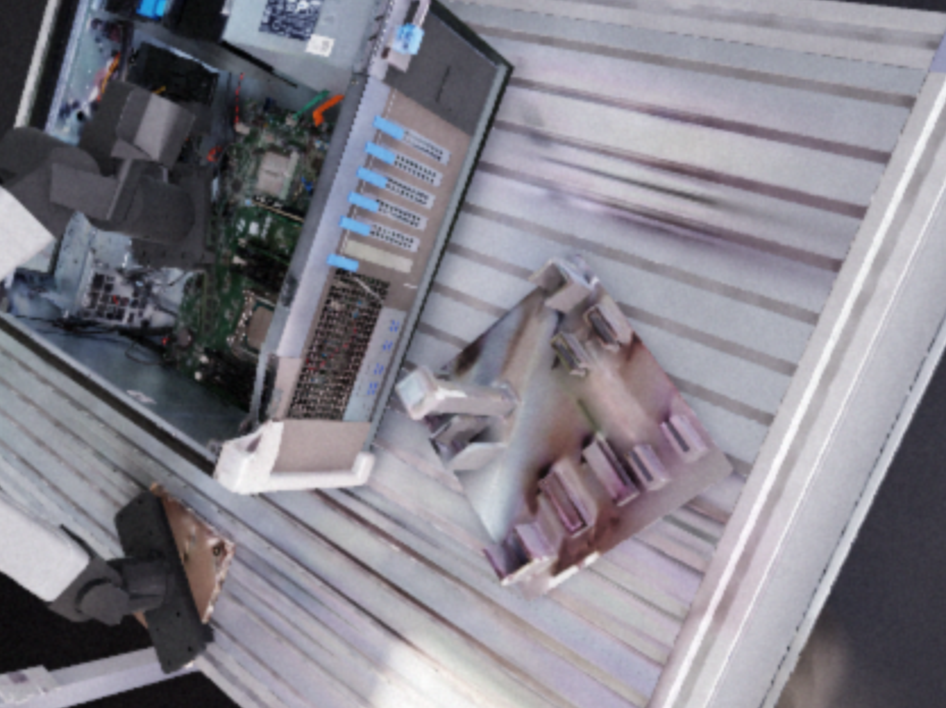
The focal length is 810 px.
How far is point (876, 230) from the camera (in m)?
0.570
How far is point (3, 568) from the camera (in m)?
0.735
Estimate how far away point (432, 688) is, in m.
0.748
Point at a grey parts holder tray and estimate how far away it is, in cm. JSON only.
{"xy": [579, 377], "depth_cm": 68.3}
